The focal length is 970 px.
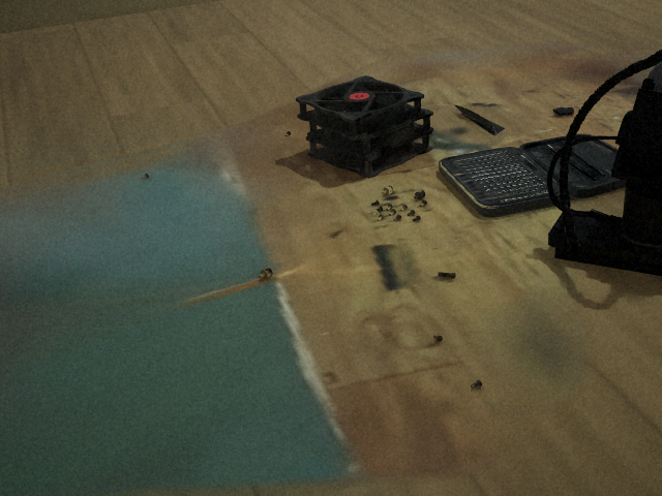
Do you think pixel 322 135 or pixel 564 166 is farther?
pixel 322 135

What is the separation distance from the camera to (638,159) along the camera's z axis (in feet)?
3.104

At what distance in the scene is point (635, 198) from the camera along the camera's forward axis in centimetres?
93.2

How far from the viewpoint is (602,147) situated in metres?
1.220

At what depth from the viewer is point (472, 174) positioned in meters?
1.160

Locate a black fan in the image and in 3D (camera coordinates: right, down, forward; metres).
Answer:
(373,113), at (0.053, -0.166, 1.184)

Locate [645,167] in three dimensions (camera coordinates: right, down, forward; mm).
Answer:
(309, -79, 947)

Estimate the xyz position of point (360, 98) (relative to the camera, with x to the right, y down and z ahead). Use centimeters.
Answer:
(3.8, -19.0, 122.9)

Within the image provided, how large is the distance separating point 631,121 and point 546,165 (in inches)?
10.07

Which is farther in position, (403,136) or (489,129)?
(489,129)

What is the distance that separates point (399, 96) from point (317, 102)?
111 mm

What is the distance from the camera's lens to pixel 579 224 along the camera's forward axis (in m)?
1.006

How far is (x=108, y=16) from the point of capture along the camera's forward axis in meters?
2.059

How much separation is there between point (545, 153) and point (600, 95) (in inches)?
10.28

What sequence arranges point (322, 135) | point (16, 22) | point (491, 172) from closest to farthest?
point (491, 172)
point (322, 135)
point (16, 22)

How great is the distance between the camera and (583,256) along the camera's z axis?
0.981 metres

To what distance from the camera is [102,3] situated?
7.097 ft

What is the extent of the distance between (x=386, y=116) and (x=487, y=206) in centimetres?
19.4
